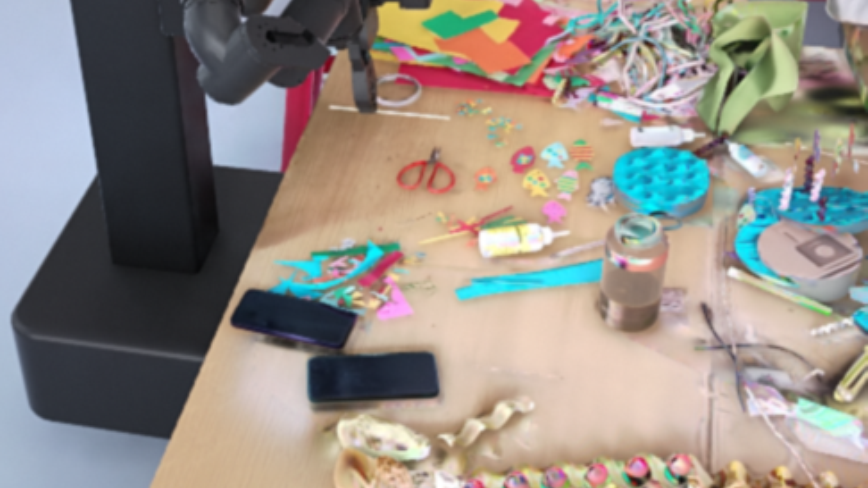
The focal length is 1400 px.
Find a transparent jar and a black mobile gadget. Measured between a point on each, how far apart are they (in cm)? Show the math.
Transparent jar: at (634, 292), depth ~ 180.4 cm
Black mobile gadget: at (259, 306), depth ~ 191.2 cm
Difference in the image plane ~ 48.7 cm
Depth difference = 191.2 - 180.4 = 10.8 cm
Distance = sqrt(difference in the image plane**2 + depth difference**2) = sqrt(48.7**2 + 10.8**2) = 49.9 cm
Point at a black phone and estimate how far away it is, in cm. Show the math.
Location: (400, 378)
Edge pixels: (307, 380), (437, 374)
Size in the image = sqrt((437 - 307)**2 + (380 - 374)**2) = 130 px
True size ~ 16.6 cm
Depth = focal length * true size / size in the image = 1400 * 16.6 / 130 = 178.8 cm
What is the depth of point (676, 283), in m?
1.927
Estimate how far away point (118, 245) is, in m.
2.663
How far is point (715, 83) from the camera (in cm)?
220.1
